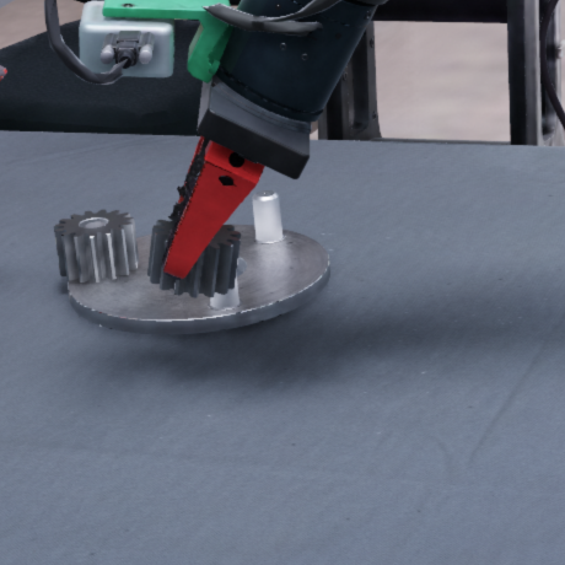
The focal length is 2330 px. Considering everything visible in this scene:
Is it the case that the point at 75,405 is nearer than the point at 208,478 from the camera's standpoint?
No

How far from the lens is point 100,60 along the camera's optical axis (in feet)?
3.443

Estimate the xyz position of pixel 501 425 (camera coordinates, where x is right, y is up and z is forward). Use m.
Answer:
(0.097, -0.063, 1.027)

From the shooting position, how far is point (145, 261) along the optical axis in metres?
1.240

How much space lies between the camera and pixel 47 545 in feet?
3.144

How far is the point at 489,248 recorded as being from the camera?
1.233 meters

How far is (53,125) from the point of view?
9.026 feet

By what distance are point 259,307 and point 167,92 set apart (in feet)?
5.418

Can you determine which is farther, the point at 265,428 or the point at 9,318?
the point at 9,318

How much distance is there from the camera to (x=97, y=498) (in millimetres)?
996

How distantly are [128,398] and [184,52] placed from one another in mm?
1894

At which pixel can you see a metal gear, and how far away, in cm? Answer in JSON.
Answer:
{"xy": [84, 252], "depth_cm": 121.1}

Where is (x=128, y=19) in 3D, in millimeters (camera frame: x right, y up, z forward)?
(-70, 119, 1056)

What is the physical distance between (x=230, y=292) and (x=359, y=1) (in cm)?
18.6

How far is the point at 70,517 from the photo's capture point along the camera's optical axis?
0.981 m

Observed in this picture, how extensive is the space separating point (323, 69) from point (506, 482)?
20.9 cm

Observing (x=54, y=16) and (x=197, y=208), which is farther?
(x=197, y=208)

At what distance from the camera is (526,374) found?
107.7cm
